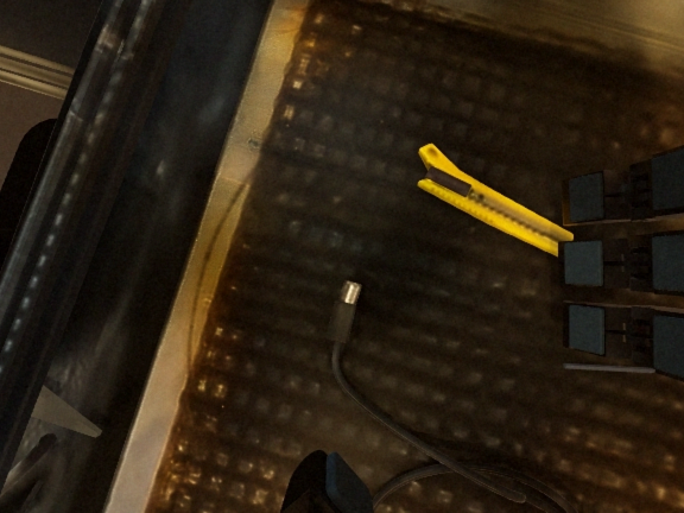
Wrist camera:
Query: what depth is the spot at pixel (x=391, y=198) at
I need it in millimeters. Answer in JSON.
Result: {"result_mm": 195}
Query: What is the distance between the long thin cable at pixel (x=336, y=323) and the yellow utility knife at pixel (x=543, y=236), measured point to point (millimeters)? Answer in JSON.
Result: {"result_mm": 136}
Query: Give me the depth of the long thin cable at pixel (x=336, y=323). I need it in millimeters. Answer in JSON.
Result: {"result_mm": 183}
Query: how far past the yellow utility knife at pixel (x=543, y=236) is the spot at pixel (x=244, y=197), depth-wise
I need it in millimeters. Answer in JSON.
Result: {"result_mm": 39}
